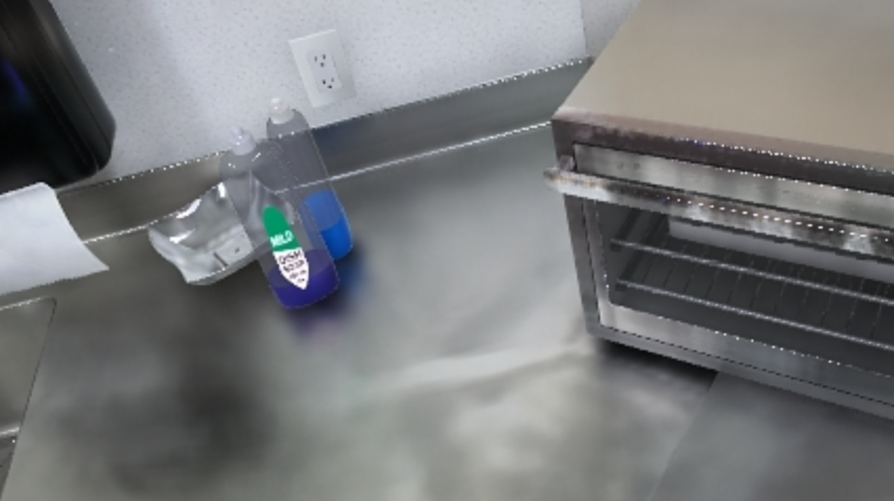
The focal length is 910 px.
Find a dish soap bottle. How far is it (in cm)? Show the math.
Position in the image: (309, 271)
Edges: (247, 237), (310, 209)
Size in pixels = √((310 - 247)² + (237 - 209)²) = 69 px
Physical size ≈ 8.4 cm
Distance = focal length × physical size / size in pixels = 910 × 8.4 / 69 = 110.8 cm
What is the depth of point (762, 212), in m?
0.747
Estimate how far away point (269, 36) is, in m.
1.263
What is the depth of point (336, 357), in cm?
113.5
